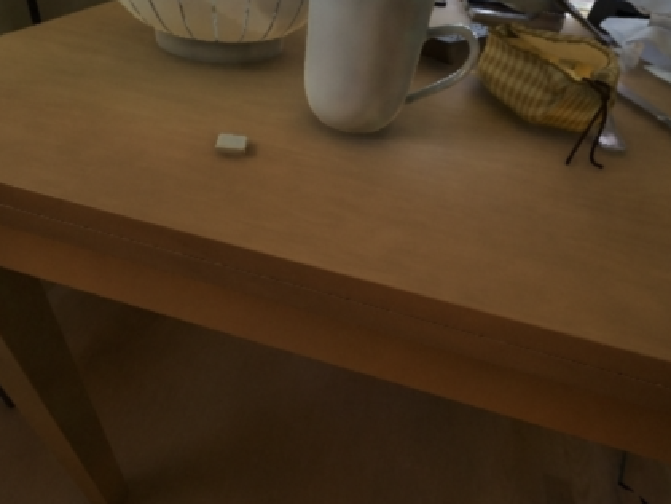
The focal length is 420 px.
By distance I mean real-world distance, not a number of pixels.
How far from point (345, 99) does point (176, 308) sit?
187mm

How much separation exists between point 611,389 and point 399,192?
0.154 meters

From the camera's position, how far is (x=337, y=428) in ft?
3.050

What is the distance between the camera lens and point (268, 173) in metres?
0.263

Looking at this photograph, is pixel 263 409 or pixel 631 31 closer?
pixel 631 31

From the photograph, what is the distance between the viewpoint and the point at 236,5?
12.98 inches

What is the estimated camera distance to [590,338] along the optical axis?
198 mm

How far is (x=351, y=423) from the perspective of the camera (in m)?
0.943

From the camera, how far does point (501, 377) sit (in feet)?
0.840

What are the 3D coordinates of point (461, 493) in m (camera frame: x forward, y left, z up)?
(0.871, -0.259, -0.499)

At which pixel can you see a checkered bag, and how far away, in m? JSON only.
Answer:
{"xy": [501, 64], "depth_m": 0.387}

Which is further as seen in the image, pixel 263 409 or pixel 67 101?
pixel 263 409

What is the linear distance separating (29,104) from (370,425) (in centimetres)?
87.8

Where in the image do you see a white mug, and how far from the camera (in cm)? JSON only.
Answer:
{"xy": [349, 43], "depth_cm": 26.5}

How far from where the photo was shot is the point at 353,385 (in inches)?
39.92

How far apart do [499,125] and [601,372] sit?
0.232 m

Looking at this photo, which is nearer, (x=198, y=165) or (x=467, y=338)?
(x=467, y=338)

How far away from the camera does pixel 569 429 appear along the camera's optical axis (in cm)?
27.4

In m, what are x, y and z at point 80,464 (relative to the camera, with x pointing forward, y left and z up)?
(0.580, 0.368, -0.307)
